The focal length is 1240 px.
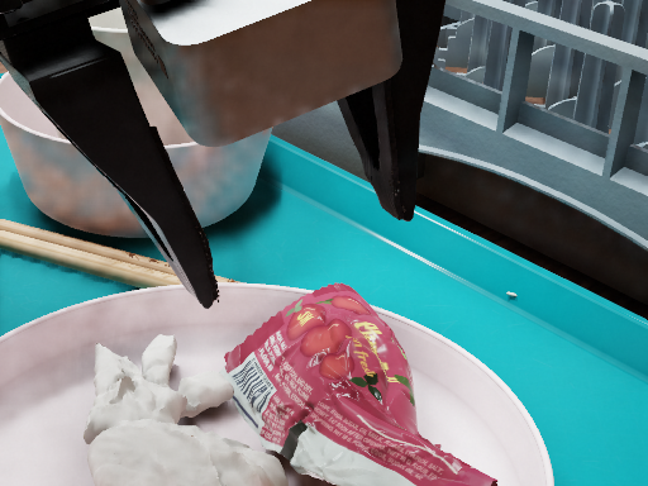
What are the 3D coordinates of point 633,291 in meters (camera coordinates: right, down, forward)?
(0.123, 0.019, 0.493)

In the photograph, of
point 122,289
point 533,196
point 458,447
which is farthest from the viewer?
point 533,196

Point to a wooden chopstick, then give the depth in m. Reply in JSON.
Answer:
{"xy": [14, 244], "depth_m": 0.488}

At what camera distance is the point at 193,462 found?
1.140 feet

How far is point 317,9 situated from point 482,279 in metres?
0.291

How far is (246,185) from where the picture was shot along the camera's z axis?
51.6 centimetres

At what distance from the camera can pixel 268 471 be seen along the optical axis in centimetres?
34.6

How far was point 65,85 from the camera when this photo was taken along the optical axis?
25.8 cm

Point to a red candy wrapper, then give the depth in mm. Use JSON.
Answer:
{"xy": [333, 361], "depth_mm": 375}

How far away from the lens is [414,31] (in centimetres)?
28.9

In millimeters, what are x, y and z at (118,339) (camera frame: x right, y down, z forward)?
(-70, 33, 424)

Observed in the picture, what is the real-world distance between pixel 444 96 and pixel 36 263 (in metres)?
0.182

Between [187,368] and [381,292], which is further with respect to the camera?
[381,292]

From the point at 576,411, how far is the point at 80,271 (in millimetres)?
196

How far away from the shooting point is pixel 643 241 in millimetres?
461

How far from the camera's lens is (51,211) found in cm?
50.3

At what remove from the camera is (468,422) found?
397mm

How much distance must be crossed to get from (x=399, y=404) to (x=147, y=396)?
3.05 inches

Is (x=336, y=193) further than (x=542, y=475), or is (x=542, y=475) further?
(x=336, y=193)
